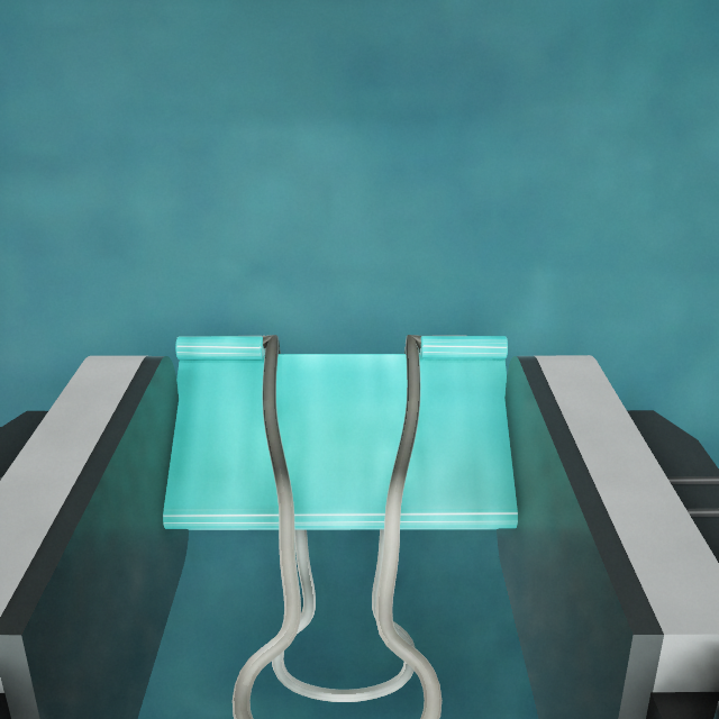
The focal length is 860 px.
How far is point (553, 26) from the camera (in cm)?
11.7
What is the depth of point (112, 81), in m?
0.118
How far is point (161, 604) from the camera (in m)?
0.074
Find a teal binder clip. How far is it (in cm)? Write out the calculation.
Position in the image: (256, 471)
Endpoints: (164, 526), (516, 526)
Apparent size = 516 - 164 = 352 px
Physical size ~ 3.1 cm
Distance from the camera = focal length * physical size / apparent size = 860 * 3.1 / 352 = 7.6 cm
